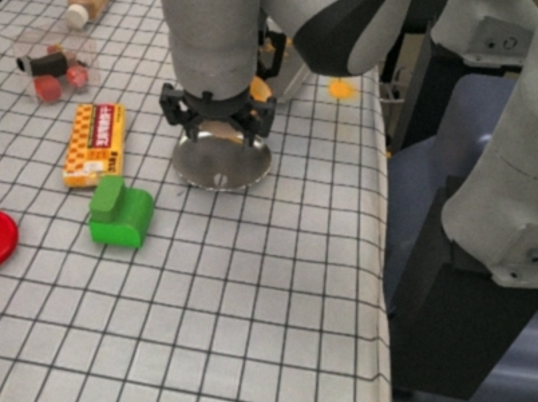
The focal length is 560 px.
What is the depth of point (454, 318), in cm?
78.4
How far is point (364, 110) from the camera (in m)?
0.92
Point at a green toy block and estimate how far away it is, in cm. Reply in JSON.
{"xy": [110, 201], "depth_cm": 66.4}
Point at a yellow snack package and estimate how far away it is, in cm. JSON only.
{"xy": [105, 135], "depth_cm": 79.6}
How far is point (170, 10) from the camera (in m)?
0.47
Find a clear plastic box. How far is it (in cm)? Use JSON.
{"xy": [58, 55], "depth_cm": 83.7}
